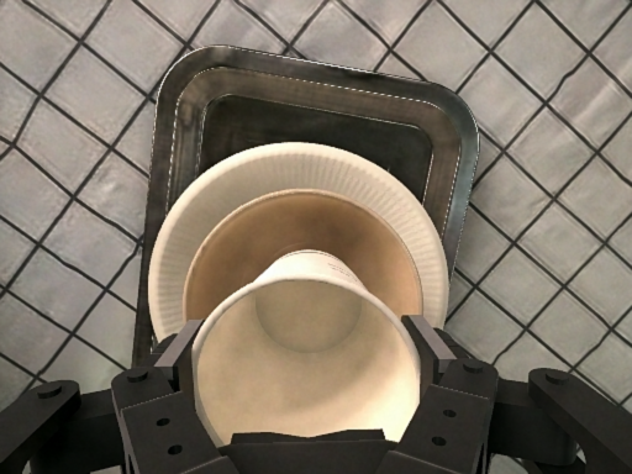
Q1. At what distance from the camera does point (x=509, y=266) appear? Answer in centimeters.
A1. 27 centimeters

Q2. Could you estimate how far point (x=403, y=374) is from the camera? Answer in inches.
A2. 6 inches

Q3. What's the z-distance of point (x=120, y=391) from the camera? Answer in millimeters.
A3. 96 millimeters

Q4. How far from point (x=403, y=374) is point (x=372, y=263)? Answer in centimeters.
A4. 10 centimeters

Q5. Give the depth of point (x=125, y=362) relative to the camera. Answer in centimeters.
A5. 27 centimeters

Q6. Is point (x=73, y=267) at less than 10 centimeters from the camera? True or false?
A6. False

